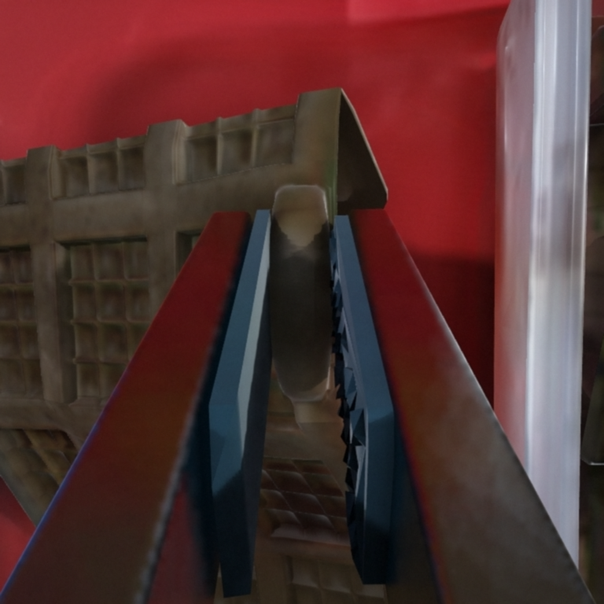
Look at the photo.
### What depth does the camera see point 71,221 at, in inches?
Point 71,221 has a depth from the camera of 5.2 inches.

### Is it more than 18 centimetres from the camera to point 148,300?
no

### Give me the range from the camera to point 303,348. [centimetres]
Measured from the camera, point 303,348 is 8.7 centimetres away.

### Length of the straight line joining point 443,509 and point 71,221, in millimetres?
Point 443,509 and point 71,221 are 116 millimetres apart.

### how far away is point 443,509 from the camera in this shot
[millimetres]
From the lens, point 443,509 is about 35 millimetres away.

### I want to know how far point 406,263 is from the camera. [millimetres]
Point 406,263 appears at a camera distance of 71 millimetres.

